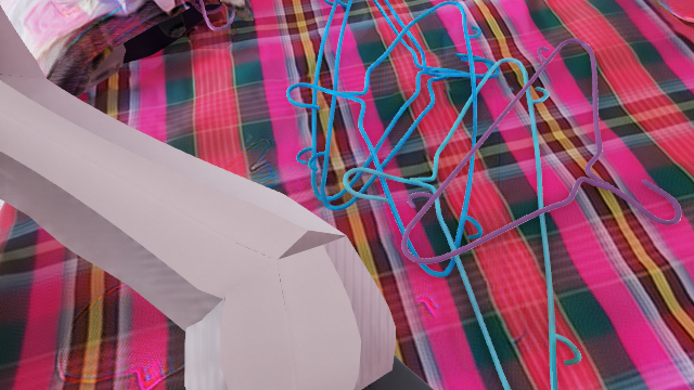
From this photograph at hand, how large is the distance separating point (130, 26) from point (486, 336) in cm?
54.8

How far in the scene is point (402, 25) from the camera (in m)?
0.587

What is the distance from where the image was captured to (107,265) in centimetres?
3.9

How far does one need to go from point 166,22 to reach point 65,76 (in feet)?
0.500

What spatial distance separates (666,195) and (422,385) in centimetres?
50.8

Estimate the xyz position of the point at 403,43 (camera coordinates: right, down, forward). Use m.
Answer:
(0.085, -0.227, 0.580)

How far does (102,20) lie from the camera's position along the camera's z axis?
18.45 inches

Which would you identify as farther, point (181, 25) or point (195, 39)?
point (195, 39)

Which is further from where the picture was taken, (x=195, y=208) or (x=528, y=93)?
(x=528, y=93)

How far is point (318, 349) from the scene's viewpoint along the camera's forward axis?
3.1 centimetres

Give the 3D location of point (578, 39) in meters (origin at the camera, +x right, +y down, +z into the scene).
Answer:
(0.333, -0.224, 0.556)

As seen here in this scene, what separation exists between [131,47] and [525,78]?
0.555 m

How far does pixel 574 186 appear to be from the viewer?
1.431 feet

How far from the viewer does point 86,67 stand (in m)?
0.500

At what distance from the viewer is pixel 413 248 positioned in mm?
410

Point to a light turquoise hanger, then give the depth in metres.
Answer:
(549, 276), 0.394 metres

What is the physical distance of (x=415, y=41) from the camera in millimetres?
567

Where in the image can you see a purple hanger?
[594,77]

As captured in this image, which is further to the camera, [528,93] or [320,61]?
[320,61]

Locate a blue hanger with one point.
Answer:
(442,76)
